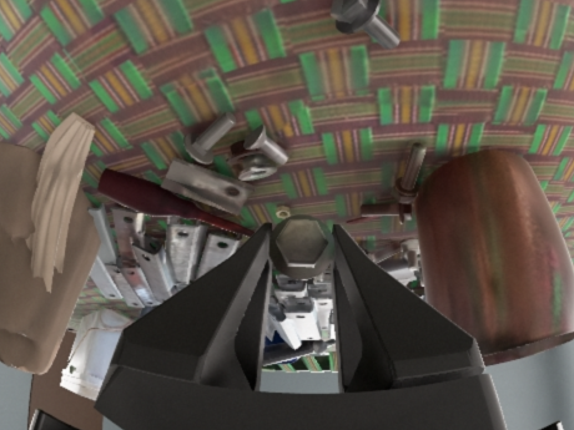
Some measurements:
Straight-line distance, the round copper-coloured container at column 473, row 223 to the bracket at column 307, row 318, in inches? ~8.3 inches
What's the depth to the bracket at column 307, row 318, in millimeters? Depth: 304 millimeters.
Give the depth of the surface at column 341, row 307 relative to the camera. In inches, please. It's about 3.9 inches away.
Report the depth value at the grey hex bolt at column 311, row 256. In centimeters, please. Maybe 9.7 centimeters.
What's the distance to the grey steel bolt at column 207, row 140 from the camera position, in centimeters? I'd estimate 16.8 centimeters.
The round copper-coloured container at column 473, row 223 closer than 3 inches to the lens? no
